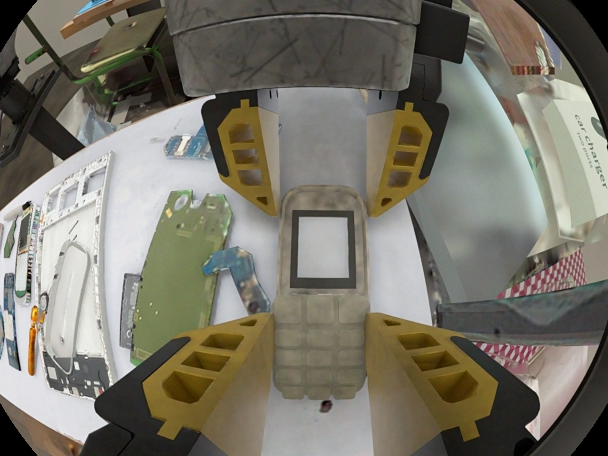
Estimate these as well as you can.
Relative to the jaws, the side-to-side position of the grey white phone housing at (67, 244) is 21.6cm to the left.
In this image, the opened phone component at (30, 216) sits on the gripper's left.
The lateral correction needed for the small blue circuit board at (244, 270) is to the left.
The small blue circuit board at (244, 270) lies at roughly 12.9cm from the camera.
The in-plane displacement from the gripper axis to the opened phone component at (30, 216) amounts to 33.2cm to the left and 2.3cm up.
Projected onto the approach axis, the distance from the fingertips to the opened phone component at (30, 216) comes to 6.0cm.
